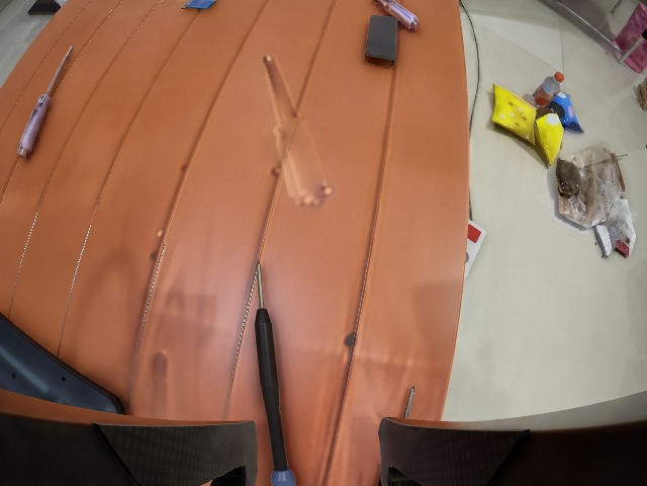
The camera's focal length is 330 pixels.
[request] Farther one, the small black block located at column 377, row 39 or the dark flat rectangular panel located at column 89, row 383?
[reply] Between the small black block located at column 377, row 39 and the dark flat rectangular panel located at column 89, row 383, the object deeper in the scene is the small black block.
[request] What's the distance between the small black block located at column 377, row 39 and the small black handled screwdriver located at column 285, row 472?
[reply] The estimated distance from the small black handled screwdriver located at column 285, row 472 to the small black block located at column 377, row 39 is 28.8 cm.
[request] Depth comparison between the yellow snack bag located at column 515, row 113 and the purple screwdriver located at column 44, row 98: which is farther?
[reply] Between the yellow snack bag located at column 515, row 113 and the purple screwdriver located at column 44, row 98, the object deeper in the scene is the yellow snack bag.
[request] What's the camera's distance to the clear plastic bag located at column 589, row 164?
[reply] The camera is separated from the clear plastic bag located at column 589, row 164 by 70.7 cm.
